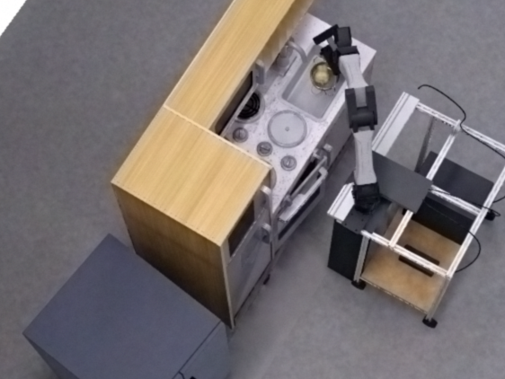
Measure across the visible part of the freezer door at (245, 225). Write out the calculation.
Real size ≈ 26.7 cm
Endpoints: (224, 259), (270, 188)
Size in pixels = √((270 - 224)² + (259 - 188)²) = 85 px
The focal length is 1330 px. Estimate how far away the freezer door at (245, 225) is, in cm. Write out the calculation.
Distance = focal length · real size / size in pixels = 1330 · 26.7 / 85 = 417.8 cm
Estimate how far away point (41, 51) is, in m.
5.202
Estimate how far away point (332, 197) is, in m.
5.063
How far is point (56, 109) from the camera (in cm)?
514.0
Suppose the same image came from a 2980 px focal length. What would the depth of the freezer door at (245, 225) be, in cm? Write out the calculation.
Distance = focal length · real size / size in pixels = 2980 · 26.7 / 85 = 936.1 cm
